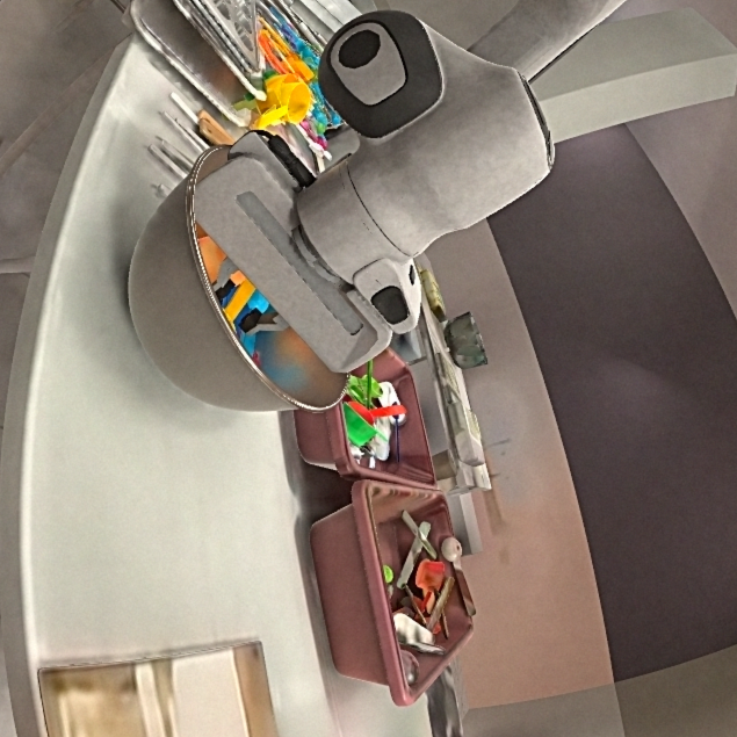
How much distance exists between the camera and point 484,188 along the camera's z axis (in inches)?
11.01

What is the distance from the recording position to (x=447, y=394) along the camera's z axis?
2.133 m

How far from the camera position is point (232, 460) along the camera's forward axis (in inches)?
16.98

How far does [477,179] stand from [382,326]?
13.9 centimetres

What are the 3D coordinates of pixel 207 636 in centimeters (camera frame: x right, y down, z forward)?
(-12.4, 20.4, 31.7)

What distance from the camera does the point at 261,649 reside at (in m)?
0.363

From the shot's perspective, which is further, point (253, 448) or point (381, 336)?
point (253, 448)

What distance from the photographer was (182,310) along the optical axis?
11.25 inches

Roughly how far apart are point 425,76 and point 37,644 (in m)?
0.406

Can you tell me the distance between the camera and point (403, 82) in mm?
264

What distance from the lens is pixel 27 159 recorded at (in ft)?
3.435

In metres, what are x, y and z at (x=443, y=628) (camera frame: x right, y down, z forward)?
(0.104, 0.356, 0.592)

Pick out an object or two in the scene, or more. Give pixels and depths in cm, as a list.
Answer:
- maroon utensil basket [396, 532]: 73.0 cm

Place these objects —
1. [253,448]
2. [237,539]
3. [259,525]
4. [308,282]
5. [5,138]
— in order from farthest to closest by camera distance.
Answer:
1. [5,138]
2. [253,448]
3. [259,525]
4. [237,539]
5. [308,282]

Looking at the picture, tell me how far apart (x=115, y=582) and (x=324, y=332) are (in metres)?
0.247

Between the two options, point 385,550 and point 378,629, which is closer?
point 378,629

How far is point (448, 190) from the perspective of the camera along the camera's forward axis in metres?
0.282

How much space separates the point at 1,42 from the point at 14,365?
1522mm
